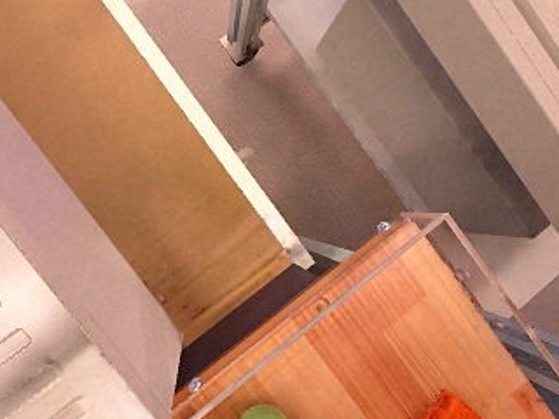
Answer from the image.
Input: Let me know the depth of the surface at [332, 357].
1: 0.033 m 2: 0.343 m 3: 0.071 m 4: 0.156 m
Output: 4
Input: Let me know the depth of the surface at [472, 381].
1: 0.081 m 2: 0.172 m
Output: 2
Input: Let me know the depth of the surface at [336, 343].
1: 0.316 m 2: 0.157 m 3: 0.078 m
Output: 2
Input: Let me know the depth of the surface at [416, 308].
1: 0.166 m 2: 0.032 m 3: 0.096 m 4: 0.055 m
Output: 1
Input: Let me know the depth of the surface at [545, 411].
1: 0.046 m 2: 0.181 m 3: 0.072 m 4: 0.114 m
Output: 2
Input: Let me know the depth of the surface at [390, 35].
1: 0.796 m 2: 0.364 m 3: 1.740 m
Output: 2
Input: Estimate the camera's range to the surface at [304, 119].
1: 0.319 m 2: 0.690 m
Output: 2
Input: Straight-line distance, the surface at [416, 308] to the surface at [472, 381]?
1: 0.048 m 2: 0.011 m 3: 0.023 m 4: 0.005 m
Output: 1
